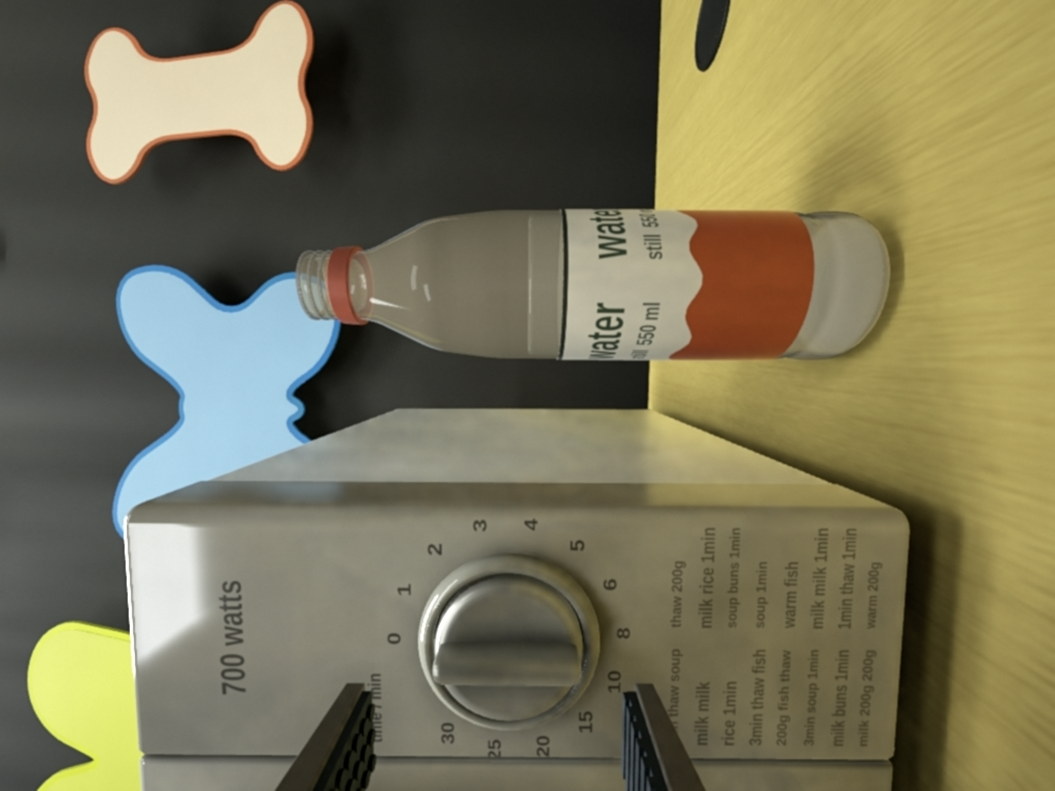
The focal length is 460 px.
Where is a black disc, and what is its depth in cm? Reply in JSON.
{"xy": [712, 25], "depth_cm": 31.9}
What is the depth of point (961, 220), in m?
0.14
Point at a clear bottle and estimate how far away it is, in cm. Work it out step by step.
Pixel: (456, 261)
Endpoints: (295, 284), (889, 284)
Apparent span = 889 − 295 = 594 px
Physical span ≈ 21.3 cm
Distance from the camera = focal length × physical span / apparent span = 460 × 21.3 / 594 = 16.5 cm
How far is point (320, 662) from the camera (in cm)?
13.8
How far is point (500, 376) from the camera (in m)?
0.57
